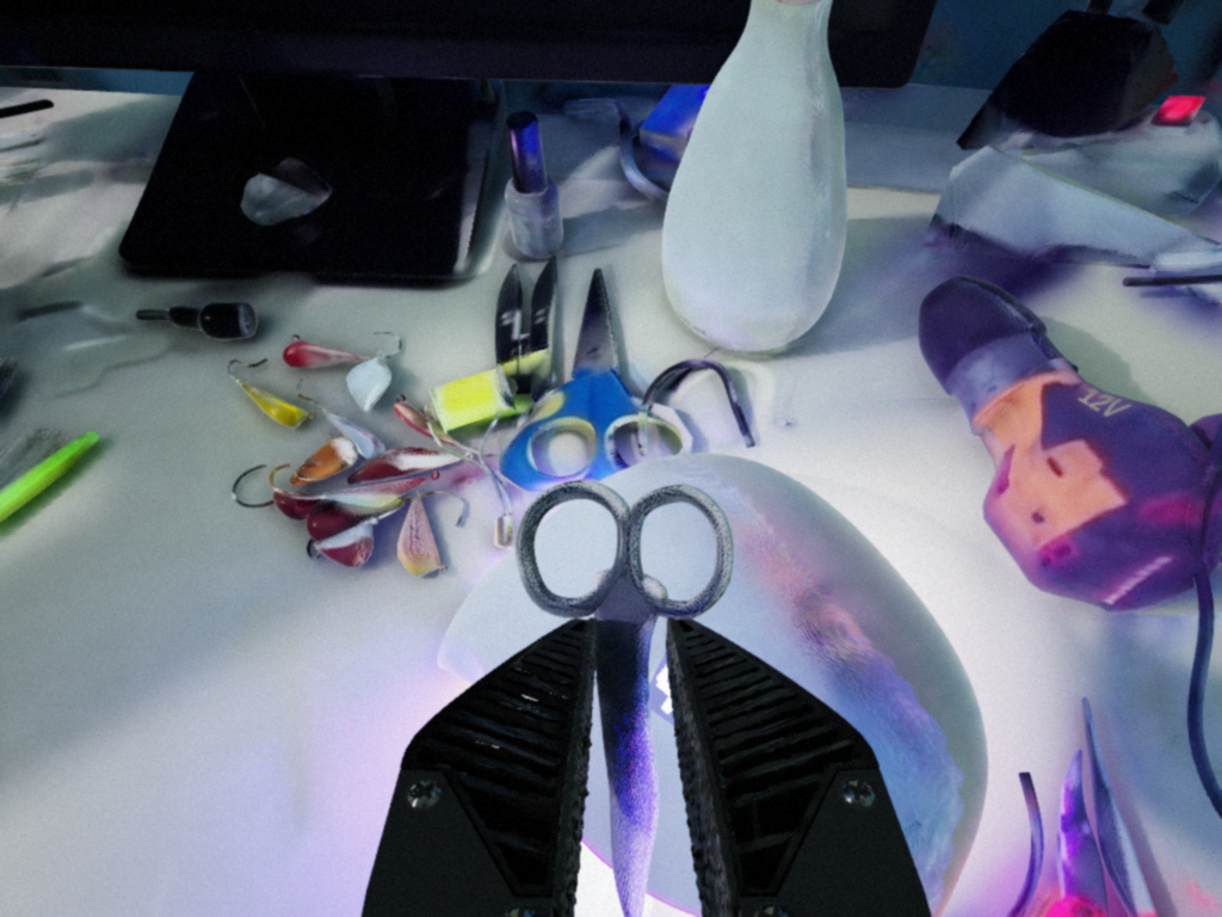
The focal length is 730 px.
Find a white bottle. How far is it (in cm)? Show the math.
Pixel: (747, 216)
Opposite edges: (675, 175), (846, 175)
Span in the image = 846 − 675 = 171 px
Actual span ≈ 7.0 cm
Distance from the camera = focal length × actual span / span in the image = 730 × 7.0 / 171 = 29.9 cm
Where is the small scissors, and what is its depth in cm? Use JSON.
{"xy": [623, 638], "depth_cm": 15.7}
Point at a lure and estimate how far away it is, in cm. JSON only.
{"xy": [16, 486], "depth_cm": 33.0}
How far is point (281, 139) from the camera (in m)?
0.429
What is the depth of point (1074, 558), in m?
0.260
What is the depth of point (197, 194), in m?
0.414
